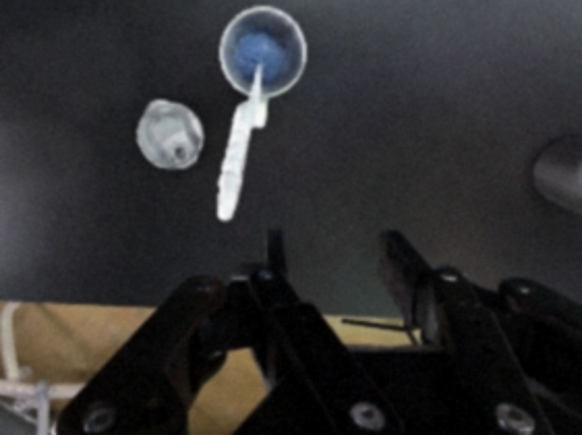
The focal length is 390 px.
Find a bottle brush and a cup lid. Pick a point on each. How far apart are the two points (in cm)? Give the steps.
Bottle brush: at (270, 50), depth ≈ 41.2 cm
Cup lid: at (164, 146), depth ≈ 52.7 cm
Difference across the image ≈ 16.7 cm
Depth difference = 52.7 - 41.2 = 11.5 cm
Straight-line distance = √(difference across the image² + depth difference²) = √(16.7² + 11.5²) = 20.3 cm
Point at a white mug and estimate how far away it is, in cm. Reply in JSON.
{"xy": [295, 27], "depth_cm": 37.6}
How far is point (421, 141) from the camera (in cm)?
53.8
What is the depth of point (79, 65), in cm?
50.5
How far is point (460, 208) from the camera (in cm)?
56.8
